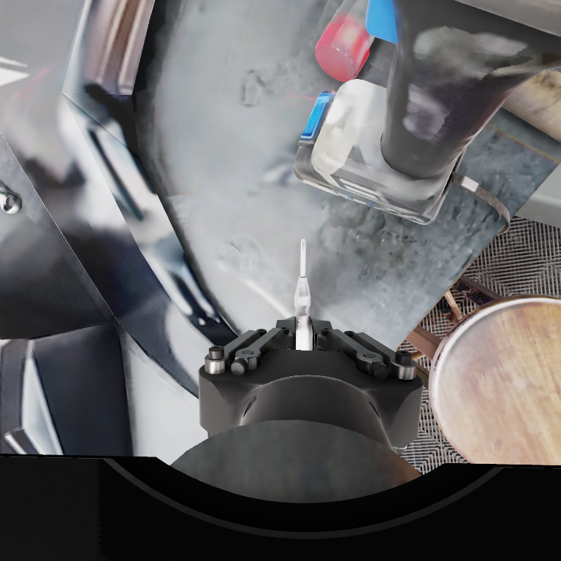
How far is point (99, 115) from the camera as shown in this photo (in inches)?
9.41

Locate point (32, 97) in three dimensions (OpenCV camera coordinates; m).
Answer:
(-0.196, -0.145, 0.236)

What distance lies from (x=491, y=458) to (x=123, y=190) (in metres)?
0.570

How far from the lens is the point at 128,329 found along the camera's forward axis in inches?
10.37

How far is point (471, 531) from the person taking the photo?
13 mm

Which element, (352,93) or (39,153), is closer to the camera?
(352,93)

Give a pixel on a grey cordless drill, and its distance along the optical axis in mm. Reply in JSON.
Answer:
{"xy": [348, 147], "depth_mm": 176}

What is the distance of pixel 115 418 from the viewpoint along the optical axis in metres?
0.273

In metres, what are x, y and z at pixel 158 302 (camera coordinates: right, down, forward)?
(-0.100, 0.018, 0.244)

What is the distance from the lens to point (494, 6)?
6.2cm

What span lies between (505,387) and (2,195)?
0.642 metres

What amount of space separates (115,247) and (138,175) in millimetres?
64

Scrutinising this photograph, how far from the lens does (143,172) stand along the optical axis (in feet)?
0.844

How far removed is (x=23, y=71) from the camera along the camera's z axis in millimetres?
236

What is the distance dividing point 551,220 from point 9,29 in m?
1.246

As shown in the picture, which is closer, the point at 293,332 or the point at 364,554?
the point at 364,554

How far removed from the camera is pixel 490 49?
7.6 centimetres
